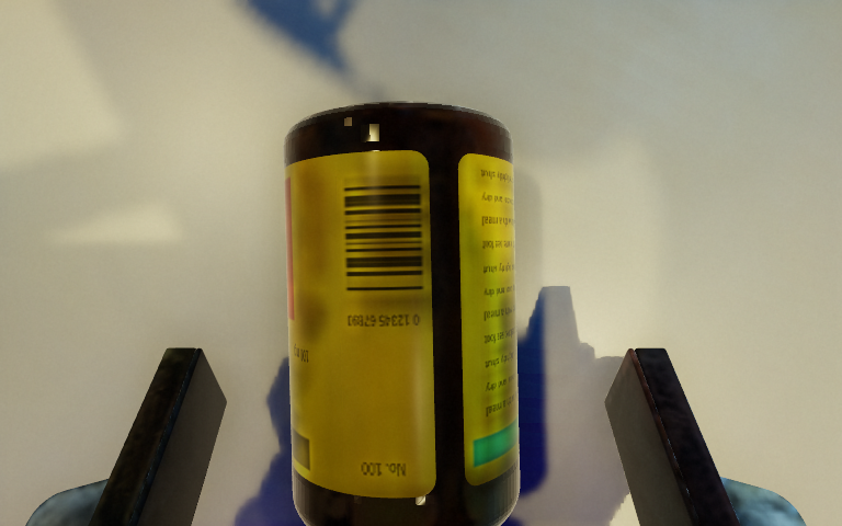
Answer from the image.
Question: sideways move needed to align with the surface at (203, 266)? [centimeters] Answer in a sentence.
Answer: For the fingers to line up with the surface at (203, 266), the hand should shift 5.8 cm to the left.

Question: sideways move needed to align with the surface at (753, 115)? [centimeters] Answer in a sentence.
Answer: For the fingers to line up with the surface at (753, 115), the hand should shift 9.0 cm to the right.

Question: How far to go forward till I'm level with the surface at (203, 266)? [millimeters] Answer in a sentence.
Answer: Only counting the approach direction, the surface at (203, 266) is forward of the fingertip plane by 23 mm.

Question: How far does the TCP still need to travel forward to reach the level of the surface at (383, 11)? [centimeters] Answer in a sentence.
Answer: Moving straight along its axis, the tool tip reaches the level of the surface at (383, 11) after 6.9 cm.

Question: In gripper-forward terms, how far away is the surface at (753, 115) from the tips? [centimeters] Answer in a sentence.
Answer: Counting only the direction the gripper points, the surface at (753, 115) is ahead of the jaw tips by 5.0 cm.

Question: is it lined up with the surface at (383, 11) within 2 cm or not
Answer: No.

